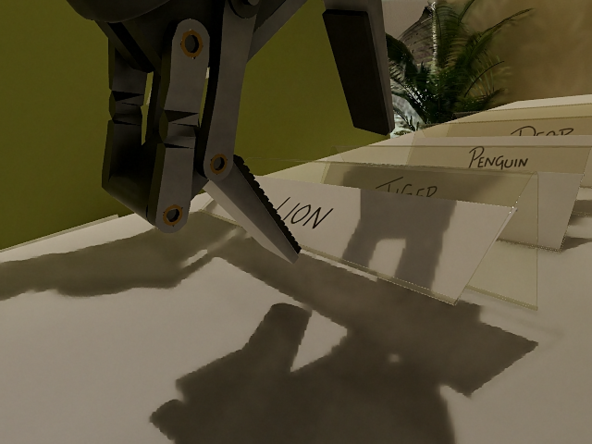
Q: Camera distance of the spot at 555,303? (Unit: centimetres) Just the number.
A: 15.0
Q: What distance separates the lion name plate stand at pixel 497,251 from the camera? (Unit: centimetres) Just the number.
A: 15.0
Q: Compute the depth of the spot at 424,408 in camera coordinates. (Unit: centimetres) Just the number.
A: 11.1
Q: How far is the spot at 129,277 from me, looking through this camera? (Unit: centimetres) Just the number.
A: 24.3
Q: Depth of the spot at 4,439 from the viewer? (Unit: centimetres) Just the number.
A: 12.5
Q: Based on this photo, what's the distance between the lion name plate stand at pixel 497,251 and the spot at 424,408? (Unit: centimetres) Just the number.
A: 7.2
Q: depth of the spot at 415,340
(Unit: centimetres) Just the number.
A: 14.1
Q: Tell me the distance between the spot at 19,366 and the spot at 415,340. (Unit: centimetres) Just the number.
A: 16.8
